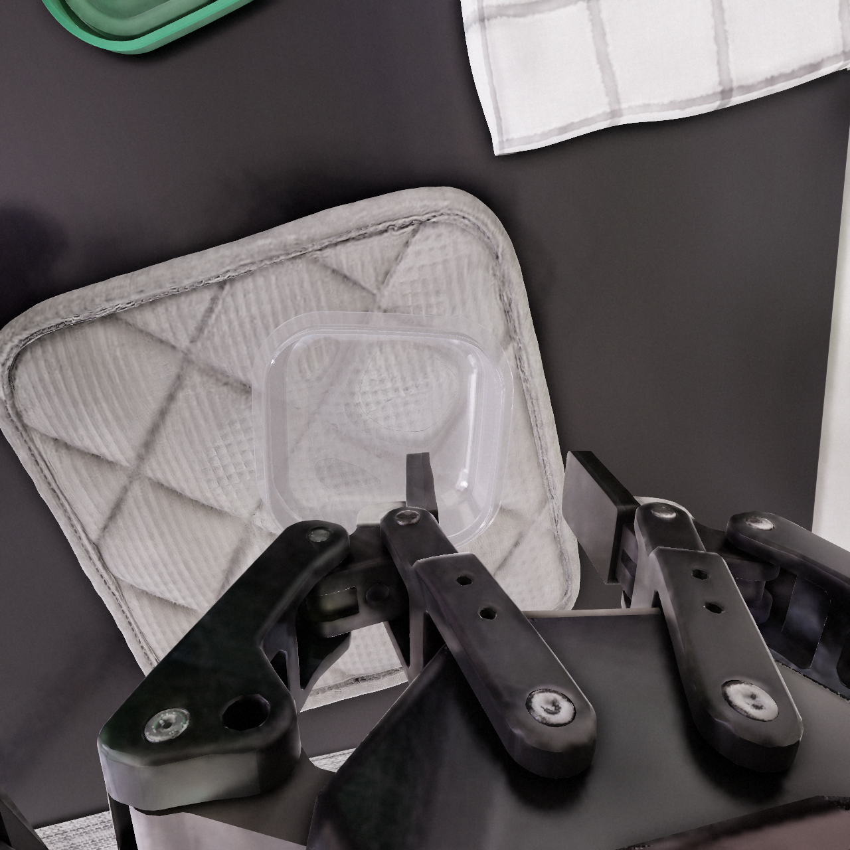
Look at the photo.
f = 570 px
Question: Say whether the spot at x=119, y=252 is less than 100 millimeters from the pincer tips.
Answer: No

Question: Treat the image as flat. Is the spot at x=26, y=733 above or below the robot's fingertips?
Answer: In the image, the spot at x=26, y=733 is below the robot's fingertips.

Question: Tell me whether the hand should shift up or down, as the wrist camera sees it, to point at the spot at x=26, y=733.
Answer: Seen from the hand camera, aiming at the spot at x=26, y=733 calls for a shift down.

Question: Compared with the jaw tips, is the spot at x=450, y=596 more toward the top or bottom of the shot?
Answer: The spot at x=450, y=596 is closer to the bottom edge than the jaw tips.

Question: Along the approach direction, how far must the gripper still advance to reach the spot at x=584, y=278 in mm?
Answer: Moving straight along its axis, the tool tip reaches the level of the spot at x=584, y=278 after 71 millimeters.

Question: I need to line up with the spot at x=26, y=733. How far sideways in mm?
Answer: Laterally, the spot at x=26, y=733 lies away from the gripper tips by 215 millimeters to the left.

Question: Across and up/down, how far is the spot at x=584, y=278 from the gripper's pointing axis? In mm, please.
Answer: To line the gripper up with the spot at x=584, y=278 in its own frame, it should move 46 millimeters to the right and 52 millimeters up.

